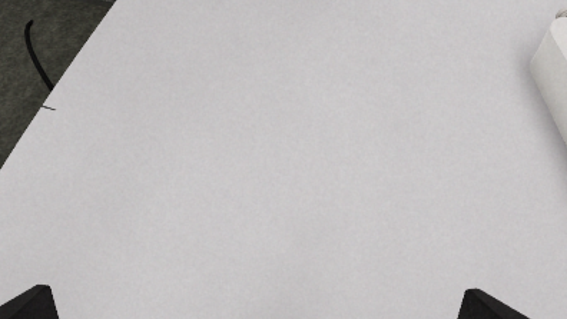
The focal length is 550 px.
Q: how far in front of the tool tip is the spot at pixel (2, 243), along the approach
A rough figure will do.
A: About 0.08m along the axis.
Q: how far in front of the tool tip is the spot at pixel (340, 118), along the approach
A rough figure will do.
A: About 0.15m along the axis.
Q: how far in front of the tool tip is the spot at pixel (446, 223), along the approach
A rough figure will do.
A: About 0.10m along the axis.
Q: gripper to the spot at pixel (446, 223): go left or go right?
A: The answer is right.
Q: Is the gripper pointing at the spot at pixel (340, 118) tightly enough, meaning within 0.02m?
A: nope
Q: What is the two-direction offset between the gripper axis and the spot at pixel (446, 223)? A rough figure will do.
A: The in-plane displacement from the gripper axis to the spot at pixel (446, 223) amounts to 0.08m right and 0.04m down.
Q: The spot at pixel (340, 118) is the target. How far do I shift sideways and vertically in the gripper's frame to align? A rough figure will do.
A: The sideways and vertical offset from the gripper's axis to the spot at pixel (340, 118) is 0.04m right and 0.02m down.
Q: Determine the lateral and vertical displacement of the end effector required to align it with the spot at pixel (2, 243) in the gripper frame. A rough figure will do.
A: The sideways and vertical offset from the gripper's axis to the spot at pixel (2, 243) is 0.11m left and 0.05m down.
